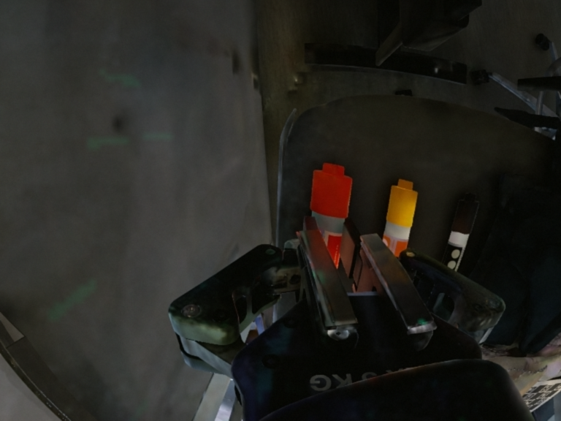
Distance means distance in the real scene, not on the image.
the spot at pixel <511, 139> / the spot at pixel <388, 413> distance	22.7 cm
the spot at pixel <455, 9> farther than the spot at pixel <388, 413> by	4.4 cm
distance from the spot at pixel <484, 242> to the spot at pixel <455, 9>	17.5 cm
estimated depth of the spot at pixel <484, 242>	17.0 cm
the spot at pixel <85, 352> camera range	18.2 cm
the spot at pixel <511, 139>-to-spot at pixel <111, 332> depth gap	7.4 cm
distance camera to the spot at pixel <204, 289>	8.9 cm
